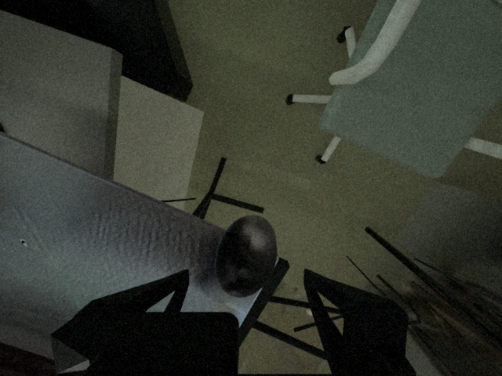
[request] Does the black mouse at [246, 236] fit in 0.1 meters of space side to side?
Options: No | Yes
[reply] Yes
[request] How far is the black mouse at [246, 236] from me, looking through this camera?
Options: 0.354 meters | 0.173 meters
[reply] 0.173 meters
